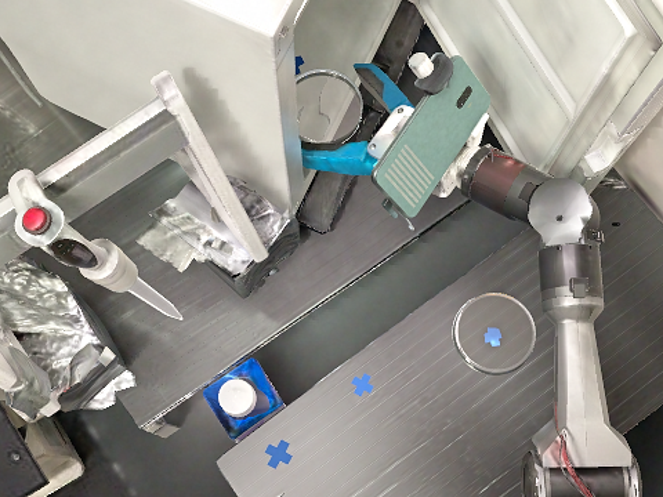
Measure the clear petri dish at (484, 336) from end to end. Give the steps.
True size ≈ 9.5 cm
Opposite edges: (493, 292), (493, 375)
Apparent size = 375 − 292 = 83 px
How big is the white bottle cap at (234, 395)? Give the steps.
True size ≈ 4.1 cm
Opposite edges: (223, 384), (250, 411)
Apparent size = √((250 − 223)² + (411 − 384)²) = 38 px
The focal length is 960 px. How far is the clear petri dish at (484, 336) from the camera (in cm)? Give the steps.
Depth = focal length × true size ÷ apparent size = 960 × 9.5 ÷ 83 = 109.9 cm
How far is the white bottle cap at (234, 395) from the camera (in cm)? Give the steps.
Depth = focal length × true size ÷ apparent size = 960 × 4.1 ÷ 38 = 103.6 cm
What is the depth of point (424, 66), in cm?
89.0
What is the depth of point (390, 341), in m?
1.10
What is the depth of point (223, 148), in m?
0.98
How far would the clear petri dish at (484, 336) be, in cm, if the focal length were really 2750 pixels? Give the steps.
Depth = focal length × true size ÷ apparent size = 2750 × 9.5 ÷ 83 = 314.8 cm
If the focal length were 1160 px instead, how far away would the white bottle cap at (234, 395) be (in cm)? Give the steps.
Depth = focal length × true size ÷ apparent size = 1160 × 4.1 ÷ 38 = 125.2 cm
